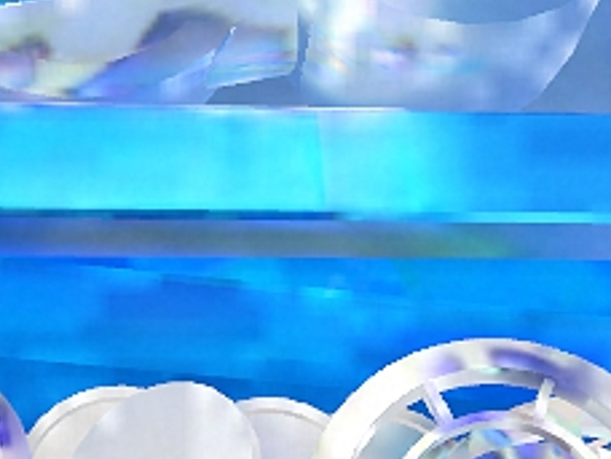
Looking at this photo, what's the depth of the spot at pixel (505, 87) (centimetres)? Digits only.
28.7
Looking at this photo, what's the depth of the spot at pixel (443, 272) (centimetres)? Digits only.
29.8
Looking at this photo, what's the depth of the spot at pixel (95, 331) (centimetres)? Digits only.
30.7
